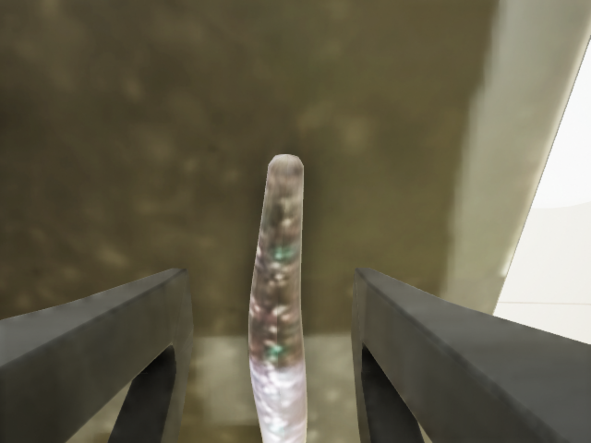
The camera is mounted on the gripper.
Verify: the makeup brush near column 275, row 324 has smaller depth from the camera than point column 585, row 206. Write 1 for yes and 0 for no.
1
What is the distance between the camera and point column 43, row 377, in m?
Somewhere near 0.05 meters.
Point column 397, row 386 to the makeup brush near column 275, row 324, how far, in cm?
Roughly 5 centimeters.
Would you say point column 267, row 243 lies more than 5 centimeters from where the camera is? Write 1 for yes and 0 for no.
1
